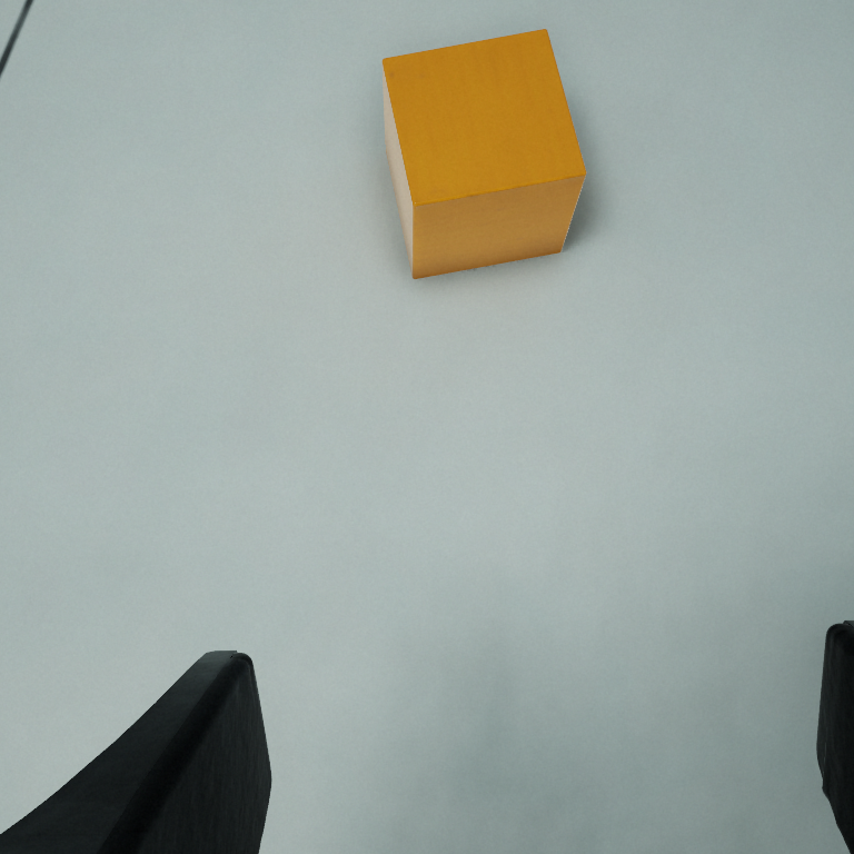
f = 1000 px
**Question:** need to line up on the orange block at (478, 171), how much each way
Use centimeters.
**Answer:** left by 0.6 and up by 4.9

**Question:** How far are the gripper fingertips from the spot at (175, 612)? Use centimeters.
**Answer:** 13.3

**Question:** Lateral shift needed to align the end effector with the spot at (565, 465)? Use centimeters.
**Answer:** right by 1.8

**Question:** Which way to the spot at (211, 622) from the tool tip, left or right?
**Answer:** left

